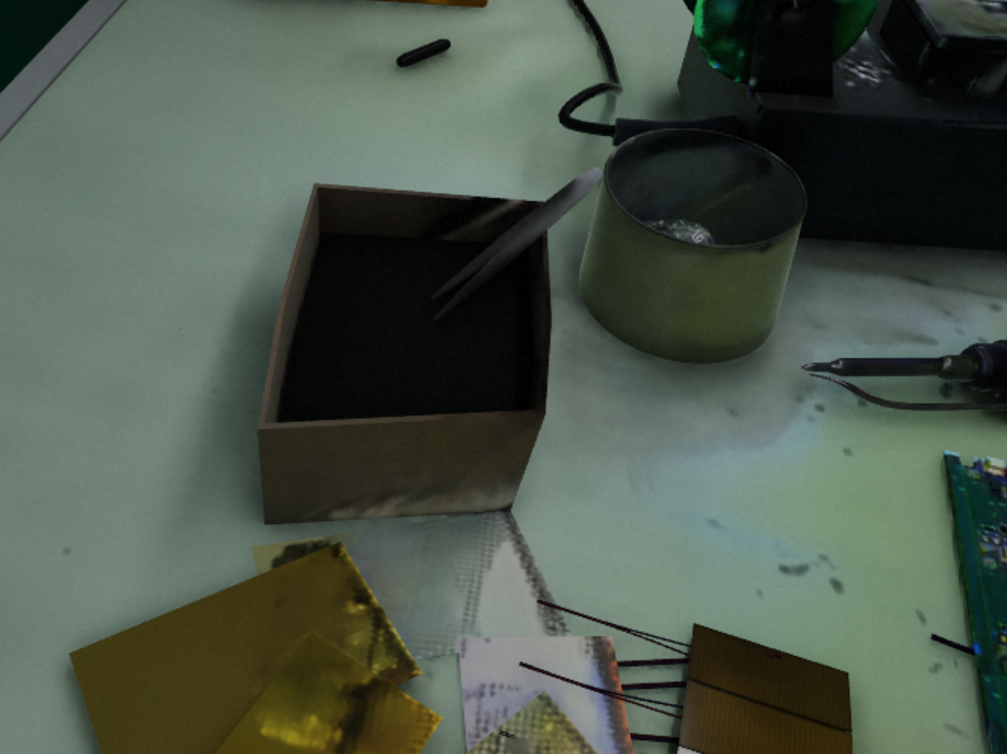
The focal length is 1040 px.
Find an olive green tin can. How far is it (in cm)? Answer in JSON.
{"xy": [723, 304], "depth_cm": 42.7}
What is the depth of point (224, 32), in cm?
63.5
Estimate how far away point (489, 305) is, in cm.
42.1
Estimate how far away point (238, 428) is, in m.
0.410
